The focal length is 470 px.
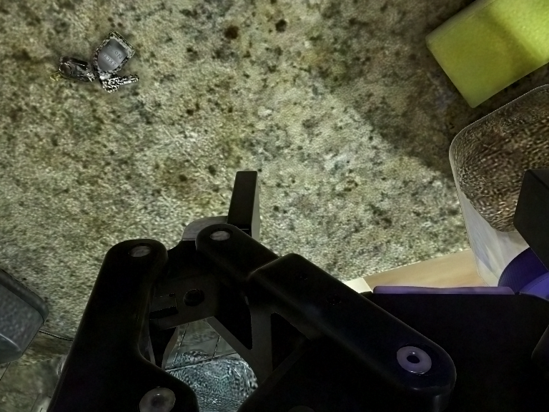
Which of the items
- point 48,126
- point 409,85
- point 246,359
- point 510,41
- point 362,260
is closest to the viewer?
point 246,359

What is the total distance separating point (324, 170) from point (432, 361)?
406mm

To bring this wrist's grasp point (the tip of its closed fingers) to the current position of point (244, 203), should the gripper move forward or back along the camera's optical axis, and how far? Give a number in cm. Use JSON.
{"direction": "back", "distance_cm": 3.5}

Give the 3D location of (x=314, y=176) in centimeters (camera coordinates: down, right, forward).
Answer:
(-3.1, 4.2, 48.2)

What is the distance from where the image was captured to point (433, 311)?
93 mm

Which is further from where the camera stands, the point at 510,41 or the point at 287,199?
the point at 287,199

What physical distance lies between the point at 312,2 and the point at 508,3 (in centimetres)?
14.1

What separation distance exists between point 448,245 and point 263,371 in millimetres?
467

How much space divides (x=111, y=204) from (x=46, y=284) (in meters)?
0.228

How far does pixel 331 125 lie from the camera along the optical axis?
0.437m

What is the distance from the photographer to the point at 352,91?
41.0cm

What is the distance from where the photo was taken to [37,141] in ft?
1.619

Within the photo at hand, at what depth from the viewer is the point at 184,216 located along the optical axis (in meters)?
0.547

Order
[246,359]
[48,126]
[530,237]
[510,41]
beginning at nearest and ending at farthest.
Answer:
[246,359]
[530,237]
[510,41]
[48,126]

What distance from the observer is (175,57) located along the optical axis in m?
0.407

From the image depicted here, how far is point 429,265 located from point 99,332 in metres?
0.660

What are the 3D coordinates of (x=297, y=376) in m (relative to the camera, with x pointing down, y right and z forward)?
(0.029, 0.004, 0.080)

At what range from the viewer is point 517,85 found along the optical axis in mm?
389

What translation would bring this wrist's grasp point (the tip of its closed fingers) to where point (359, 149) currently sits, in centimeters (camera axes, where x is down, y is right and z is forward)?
(-4.4, 4.3, 28.2)

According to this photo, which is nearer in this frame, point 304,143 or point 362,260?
point 304,143

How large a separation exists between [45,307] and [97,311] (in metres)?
0.709

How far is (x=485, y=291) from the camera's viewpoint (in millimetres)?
99

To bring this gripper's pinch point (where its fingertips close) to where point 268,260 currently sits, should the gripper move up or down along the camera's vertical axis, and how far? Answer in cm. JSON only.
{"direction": "down", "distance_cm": 2.3}

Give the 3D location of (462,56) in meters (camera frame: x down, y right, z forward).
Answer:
(-0.114, 0.144, 0.358)

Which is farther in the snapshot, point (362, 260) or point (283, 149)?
point (362, 260)

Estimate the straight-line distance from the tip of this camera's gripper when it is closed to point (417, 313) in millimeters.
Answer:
84

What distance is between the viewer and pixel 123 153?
49.1 centimetres
